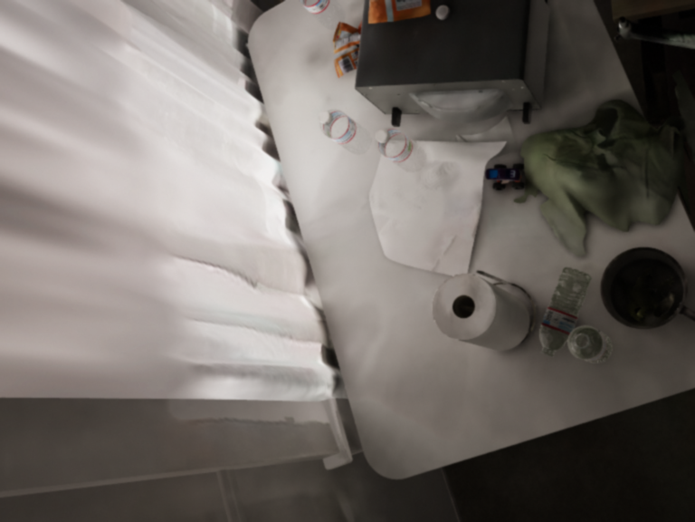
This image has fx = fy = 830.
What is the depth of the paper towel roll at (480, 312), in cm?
151.7
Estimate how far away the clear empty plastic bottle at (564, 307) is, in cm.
164.2
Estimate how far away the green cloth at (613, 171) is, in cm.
174.3
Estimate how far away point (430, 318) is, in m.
1.805
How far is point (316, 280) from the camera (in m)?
1.935
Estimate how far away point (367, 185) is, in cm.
191.9
